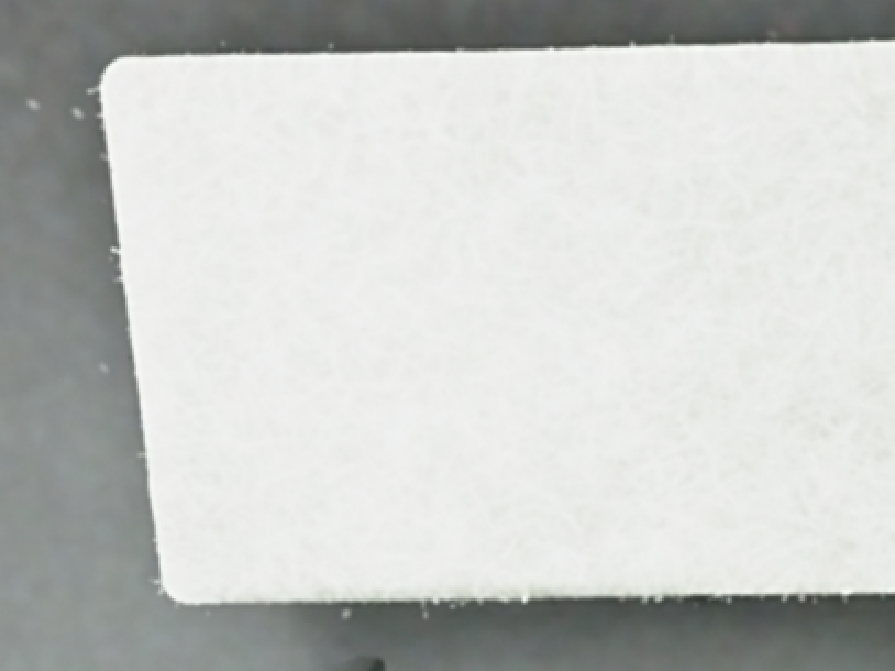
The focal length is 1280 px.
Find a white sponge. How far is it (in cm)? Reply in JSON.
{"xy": [550, 405], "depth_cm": 13.4}
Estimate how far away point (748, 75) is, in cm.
12.4
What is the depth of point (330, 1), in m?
0.150
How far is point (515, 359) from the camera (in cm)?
13.3
